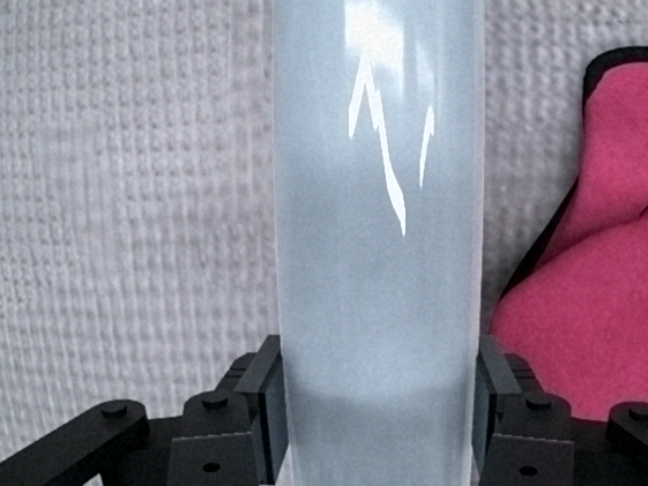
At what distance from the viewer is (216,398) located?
10.1cm

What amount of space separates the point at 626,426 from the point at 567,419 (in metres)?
0.01

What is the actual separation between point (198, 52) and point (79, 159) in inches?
3.00

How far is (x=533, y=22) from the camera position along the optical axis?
0.729 ft

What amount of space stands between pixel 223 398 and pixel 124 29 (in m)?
0.21

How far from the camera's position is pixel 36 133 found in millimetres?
258

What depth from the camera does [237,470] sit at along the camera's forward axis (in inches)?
2.81

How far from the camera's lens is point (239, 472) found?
0.232 feet

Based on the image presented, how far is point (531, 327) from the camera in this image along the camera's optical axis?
0.19 m

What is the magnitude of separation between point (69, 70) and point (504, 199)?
0.21m

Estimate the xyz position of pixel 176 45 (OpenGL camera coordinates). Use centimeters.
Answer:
(-6.8, 8.8, -24.4)

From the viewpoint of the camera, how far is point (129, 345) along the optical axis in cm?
26.9

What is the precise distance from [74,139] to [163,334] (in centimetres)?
10.2

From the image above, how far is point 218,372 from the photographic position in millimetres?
265

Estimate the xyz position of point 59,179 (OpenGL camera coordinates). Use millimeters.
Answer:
(-129, 32, -261)

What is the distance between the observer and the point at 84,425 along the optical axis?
0.306ft

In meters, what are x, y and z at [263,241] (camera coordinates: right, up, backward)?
(-0.026, 0.001, -0.252)
